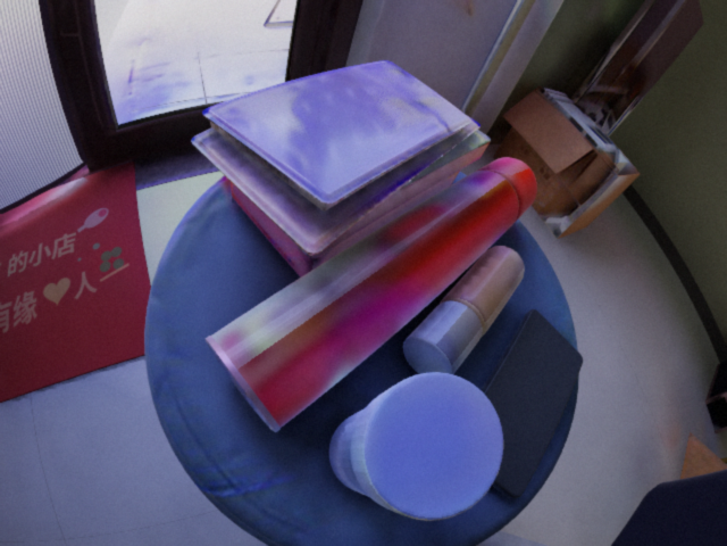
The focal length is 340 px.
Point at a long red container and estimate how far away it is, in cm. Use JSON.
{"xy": [342, 322], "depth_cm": 14.3}
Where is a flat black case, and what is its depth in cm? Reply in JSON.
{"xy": [539, 398], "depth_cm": 19.3}
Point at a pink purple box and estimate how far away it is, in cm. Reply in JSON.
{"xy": [316, 232], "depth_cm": 14.4}
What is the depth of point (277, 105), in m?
0.169
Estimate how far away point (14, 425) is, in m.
0.383
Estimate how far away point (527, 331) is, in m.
0.218
